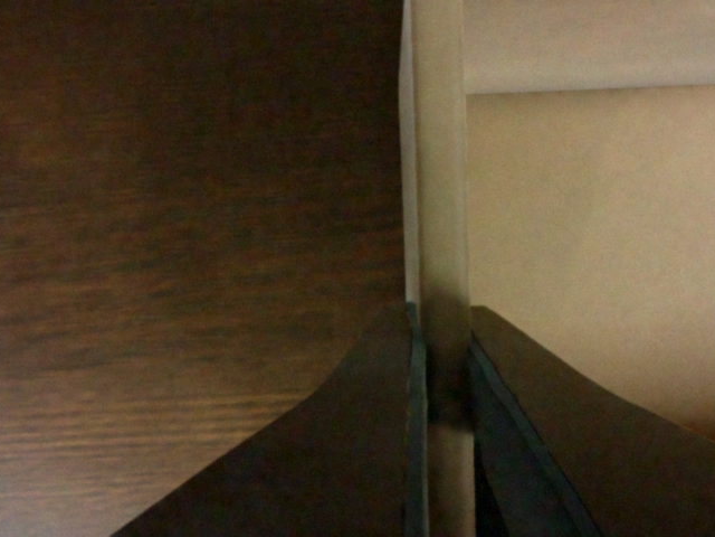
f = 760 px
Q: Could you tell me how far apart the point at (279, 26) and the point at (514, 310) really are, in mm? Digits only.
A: 83
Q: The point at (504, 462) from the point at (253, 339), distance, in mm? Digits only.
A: 127
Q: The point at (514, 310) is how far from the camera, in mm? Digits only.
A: 173
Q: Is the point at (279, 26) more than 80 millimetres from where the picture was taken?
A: Yes.
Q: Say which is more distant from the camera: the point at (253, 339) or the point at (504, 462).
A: point at (253, 339)
